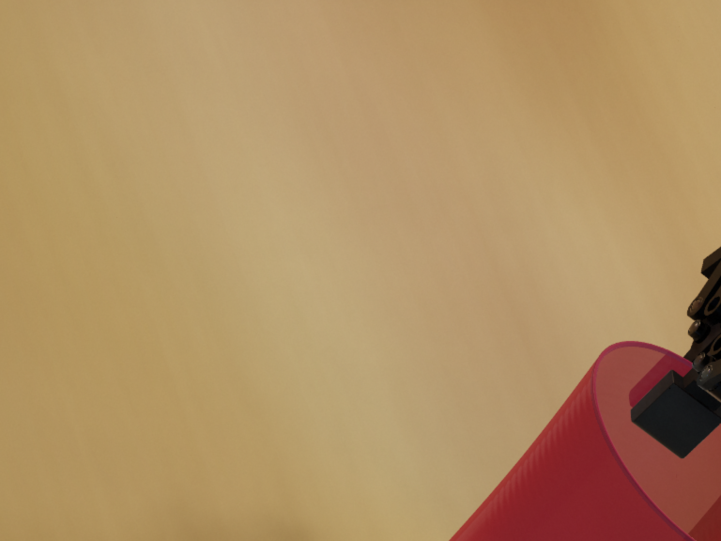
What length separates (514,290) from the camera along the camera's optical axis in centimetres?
115.3

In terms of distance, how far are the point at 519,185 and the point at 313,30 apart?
85mm

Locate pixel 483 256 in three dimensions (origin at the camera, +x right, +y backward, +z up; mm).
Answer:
(38, -1153, 4)

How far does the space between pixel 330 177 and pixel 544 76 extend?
0.16m

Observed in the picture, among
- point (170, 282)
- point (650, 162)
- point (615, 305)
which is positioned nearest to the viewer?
point (170, 282)

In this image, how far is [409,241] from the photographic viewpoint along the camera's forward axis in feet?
3.71

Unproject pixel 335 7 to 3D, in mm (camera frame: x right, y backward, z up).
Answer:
(-8, -1194, 84)

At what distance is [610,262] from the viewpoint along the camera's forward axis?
1.21 metres

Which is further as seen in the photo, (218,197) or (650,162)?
(650,162)

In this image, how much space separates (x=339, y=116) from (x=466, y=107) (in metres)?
0.07

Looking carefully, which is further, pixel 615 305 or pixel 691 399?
pixel 615 305

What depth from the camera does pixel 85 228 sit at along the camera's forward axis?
3.344ft

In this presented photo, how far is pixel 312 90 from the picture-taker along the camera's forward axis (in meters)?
1.15

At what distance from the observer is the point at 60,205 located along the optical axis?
101.8 centimetres

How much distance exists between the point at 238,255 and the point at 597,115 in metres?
0.24

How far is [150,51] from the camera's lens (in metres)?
1.10

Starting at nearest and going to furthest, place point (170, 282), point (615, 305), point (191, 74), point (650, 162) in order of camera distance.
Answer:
point (170, 282) < point (191, 74) < point (615, 305) < point (650, 162)

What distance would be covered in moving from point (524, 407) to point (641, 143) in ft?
0.62

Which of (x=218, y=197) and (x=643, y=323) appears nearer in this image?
(x=218, y=197)

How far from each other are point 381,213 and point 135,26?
0.10 m

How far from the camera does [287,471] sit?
3.308 ft

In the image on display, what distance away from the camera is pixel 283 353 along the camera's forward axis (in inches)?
41.10

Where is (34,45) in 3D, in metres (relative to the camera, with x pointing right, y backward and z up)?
(-0.093, -1.062, 0.064)
